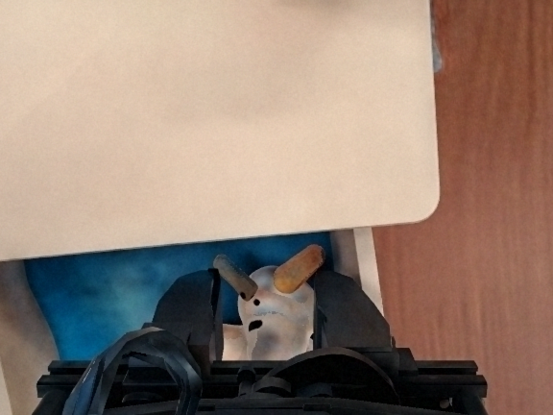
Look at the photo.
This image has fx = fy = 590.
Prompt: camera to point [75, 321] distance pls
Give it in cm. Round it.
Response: Looks like 21 cm.

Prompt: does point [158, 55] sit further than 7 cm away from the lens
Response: Yes.

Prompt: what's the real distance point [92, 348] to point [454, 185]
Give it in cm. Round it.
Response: About 16 cm, straight-line.

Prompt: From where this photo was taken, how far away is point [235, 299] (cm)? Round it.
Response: The depth is 21 cm.

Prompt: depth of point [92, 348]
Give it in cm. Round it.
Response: Looks like 21 cm.

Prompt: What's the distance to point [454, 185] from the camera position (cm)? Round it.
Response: It's 26 cm away.

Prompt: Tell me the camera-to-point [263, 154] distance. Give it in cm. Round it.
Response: 15 cm.

